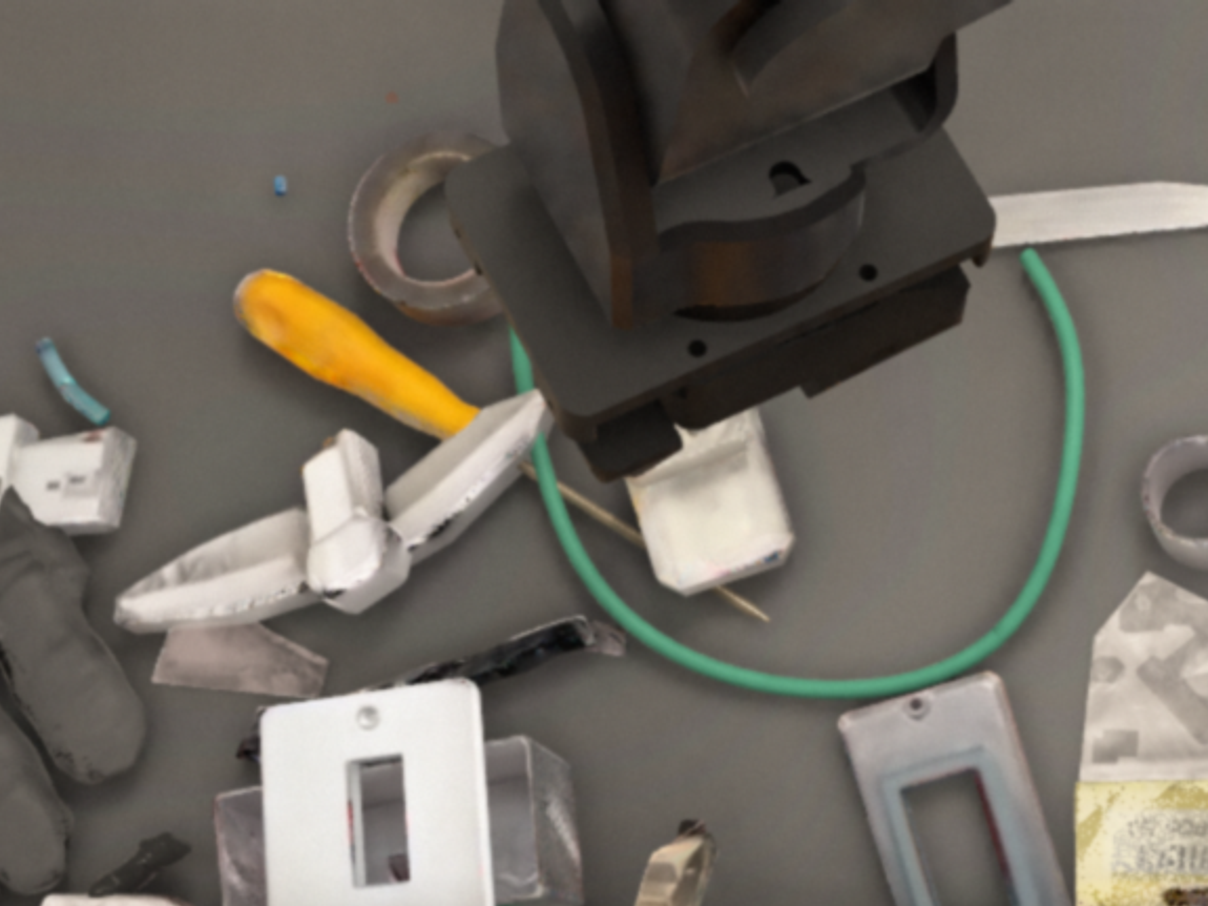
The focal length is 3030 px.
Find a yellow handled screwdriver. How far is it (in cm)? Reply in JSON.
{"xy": [316, 326], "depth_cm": 91.2}
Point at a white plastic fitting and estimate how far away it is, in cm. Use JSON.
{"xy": [261, 574], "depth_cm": 90.5}
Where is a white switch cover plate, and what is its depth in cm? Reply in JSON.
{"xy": [448, 719], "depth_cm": 84.8}
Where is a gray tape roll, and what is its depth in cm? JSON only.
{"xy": [452, 310], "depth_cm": 90.9}
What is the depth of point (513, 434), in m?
0.897
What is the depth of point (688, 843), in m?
0.759
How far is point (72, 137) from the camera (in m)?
0.975
